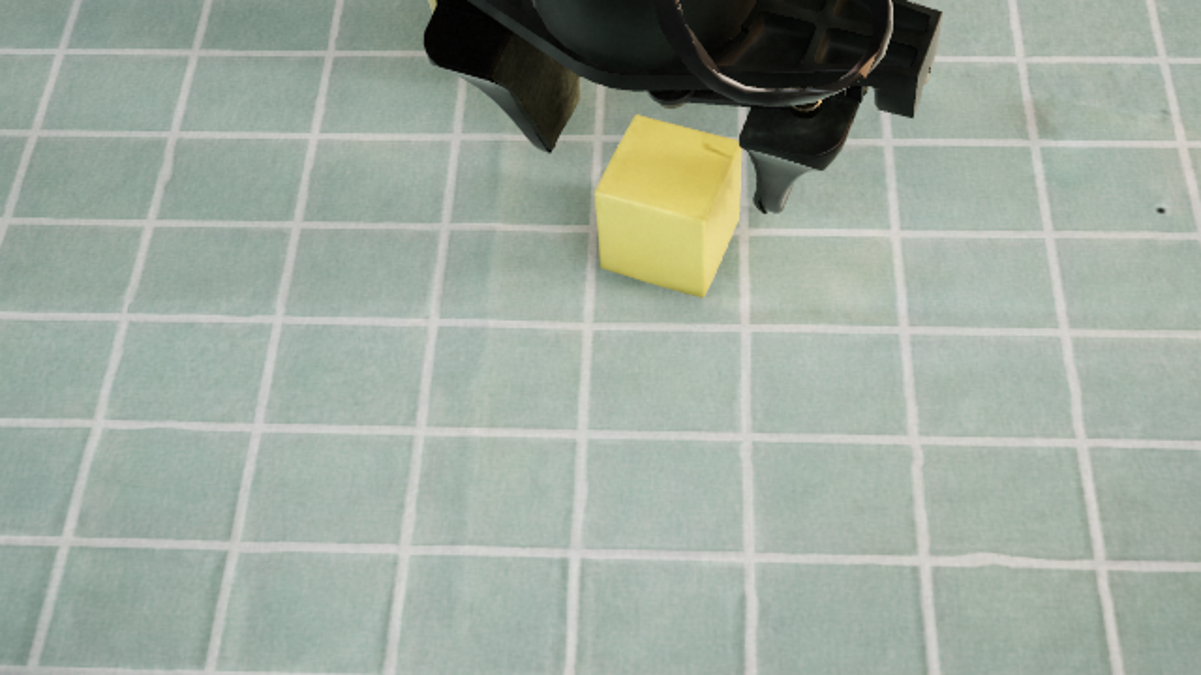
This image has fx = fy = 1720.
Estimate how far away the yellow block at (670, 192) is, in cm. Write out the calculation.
Real span ≈ 4.8 cm
Endpoints: (645, 280), (689, 127)
Span in pixels = √((689 − 645)² + (280 − 127)²) = 159 px
Distance = focal length × real span ÷ span in pixels = 1720 × 4.8 ÷ 159 = 51.9 cm
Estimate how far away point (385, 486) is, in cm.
48.1
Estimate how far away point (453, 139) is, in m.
0.56
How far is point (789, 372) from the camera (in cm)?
50.1
